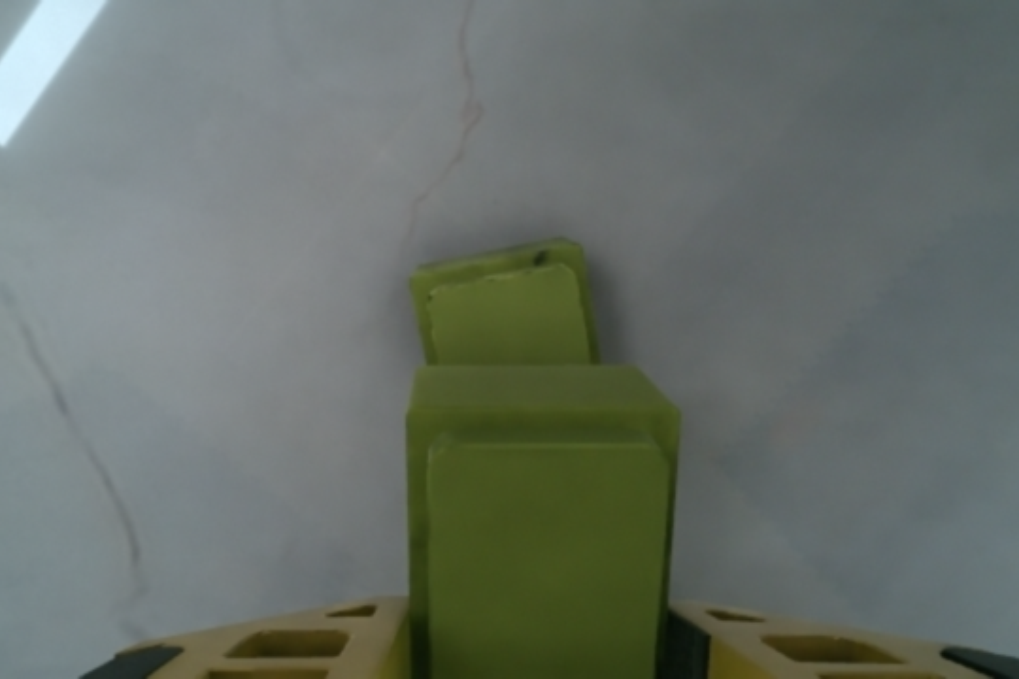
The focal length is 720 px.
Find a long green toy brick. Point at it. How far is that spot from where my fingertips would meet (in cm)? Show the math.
Where the fingertips would meet: pixel (525, 613), depth ≈ 10.5 cm
Long green toy brick: pixel (519, 529), depth ≈ 8.0 cm
Ahead = object depth - fingertip depth = 8.0 - 10.5 = -2.5 cm
Right of the fingertips ≈ -0.3 cm
Down from the fingertips ≈ -1.9 cm
Total distance = sqrt(ahead^2 + right^2 + down^2) = sqrt((-2.5)^2 + (-0.3)^2 + (-1.9)^2) = 3.2 cm
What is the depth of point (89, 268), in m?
0.149
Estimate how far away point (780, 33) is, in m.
0.139
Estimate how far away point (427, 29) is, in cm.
13.9
